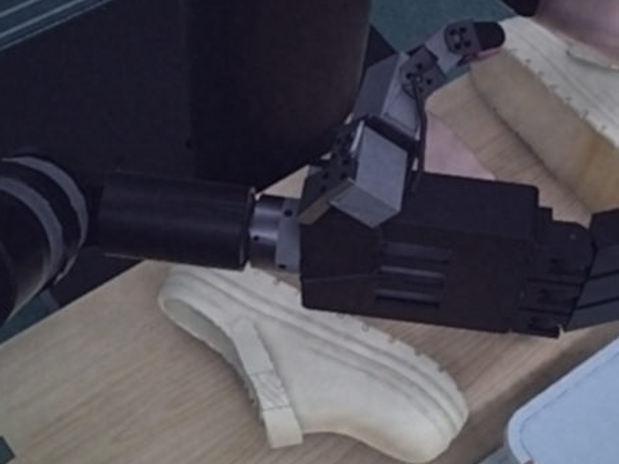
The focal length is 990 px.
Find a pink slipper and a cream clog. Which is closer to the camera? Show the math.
Pink slipper: at (590, 6), depth ≈ 54.4 cm
Cream clog: at (266, 335), depth ≈ 75.0 cm
Comparison: 54.4 < 75.0
Closer to the camera: pink slipper
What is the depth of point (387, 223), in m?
0.538
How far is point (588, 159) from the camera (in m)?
0.904
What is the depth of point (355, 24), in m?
0.829
